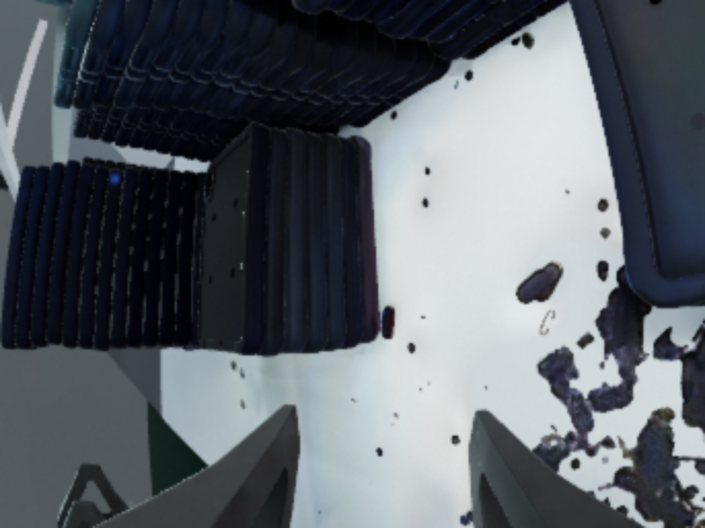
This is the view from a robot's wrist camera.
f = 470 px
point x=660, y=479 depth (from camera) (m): 0.205
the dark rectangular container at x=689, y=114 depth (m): 0.148
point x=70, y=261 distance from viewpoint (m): 0.439
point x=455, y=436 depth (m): 0.339
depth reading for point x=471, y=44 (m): 0.319
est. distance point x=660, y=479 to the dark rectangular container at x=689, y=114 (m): 0.195
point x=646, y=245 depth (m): 0.153
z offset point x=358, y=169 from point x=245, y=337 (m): 0.075
